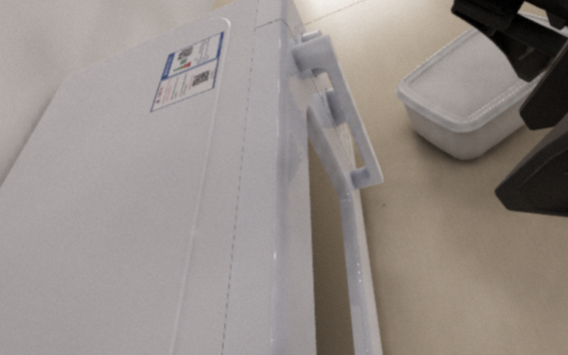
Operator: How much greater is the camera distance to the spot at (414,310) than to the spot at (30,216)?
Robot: 8.9 cm.
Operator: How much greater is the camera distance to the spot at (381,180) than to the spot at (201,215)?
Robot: 22.8 cm.
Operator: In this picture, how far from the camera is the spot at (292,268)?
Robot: 22.4 cm.
